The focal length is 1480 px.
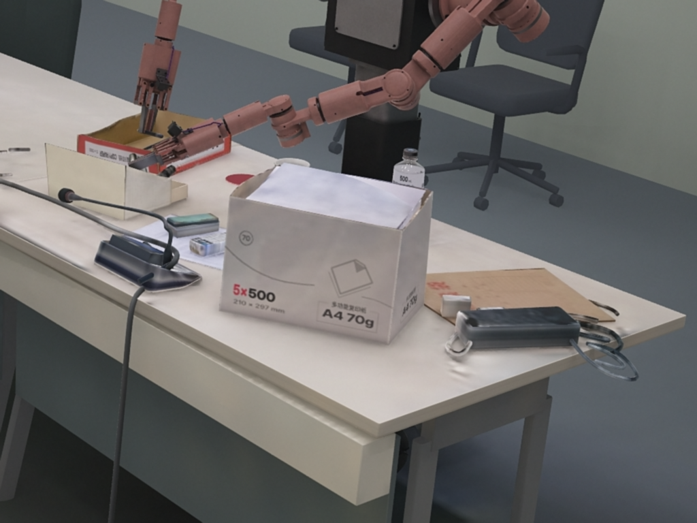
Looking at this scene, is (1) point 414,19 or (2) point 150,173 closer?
(2) point 150,173

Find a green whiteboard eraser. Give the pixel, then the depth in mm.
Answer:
(181, 223), 3034 mm

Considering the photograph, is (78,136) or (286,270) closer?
(286,270)

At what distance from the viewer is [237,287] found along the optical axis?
2664 mm

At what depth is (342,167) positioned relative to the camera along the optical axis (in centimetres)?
367.2

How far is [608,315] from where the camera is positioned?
2.83 metres

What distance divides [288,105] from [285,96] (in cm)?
2.7

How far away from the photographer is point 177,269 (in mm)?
2822

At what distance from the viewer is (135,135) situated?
3.68 metres

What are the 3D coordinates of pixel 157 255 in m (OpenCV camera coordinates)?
(-0.357, -0.012, 2.769)

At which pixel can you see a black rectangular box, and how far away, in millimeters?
(548, 331), 2656 millimeters

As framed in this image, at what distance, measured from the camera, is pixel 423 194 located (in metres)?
2.71

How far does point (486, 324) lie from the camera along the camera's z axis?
8.632 ft

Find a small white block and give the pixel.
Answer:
[455, 302]

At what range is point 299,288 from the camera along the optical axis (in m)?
2.62

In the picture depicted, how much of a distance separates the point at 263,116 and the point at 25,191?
556 millimetres

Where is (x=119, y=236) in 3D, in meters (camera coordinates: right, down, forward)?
(-0.439, -0.048, 2.836)

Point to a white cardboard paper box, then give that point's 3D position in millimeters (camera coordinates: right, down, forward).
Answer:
(344, 276), at (-8, 26, 2588)

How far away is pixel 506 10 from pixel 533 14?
0.211 ft

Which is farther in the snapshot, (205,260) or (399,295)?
(205,260)

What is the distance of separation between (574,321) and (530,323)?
0.292 feet
